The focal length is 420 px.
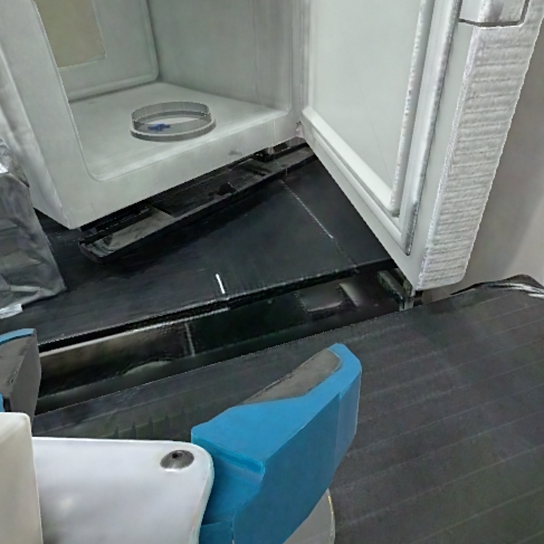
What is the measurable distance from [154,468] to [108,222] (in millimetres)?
392

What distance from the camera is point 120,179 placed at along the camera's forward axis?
0.39m

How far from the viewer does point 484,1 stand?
0.639 feet

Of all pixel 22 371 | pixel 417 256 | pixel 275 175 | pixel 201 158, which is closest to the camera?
pixel 22 371

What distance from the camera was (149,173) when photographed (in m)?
0.41

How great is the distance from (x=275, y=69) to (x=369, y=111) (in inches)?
9.32

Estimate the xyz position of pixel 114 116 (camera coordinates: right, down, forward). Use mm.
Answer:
(-192, -189, 532)

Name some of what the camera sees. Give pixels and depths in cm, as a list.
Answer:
- clear petri dish [178, 115]: 51.8 cm

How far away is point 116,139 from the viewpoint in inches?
18.20

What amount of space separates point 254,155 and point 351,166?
0.21 metres

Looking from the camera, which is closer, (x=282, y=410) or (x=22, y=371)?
(x=282, y=410)

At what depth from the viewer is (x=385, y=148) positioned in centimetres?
31.1

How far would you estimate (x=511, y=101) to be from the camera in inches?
8.85

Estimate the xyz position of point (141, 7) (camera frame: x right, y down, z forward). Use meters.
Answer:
(-0.184, -0.373, 0.618)

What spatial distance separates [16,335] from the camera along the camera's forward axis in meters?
0.18

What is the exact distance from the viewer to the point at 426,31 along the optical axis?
0.24 meters

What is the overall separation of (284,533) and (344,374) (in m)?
0.06

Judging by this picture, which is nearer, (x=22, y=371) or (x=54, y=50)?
(x=22, y=371)
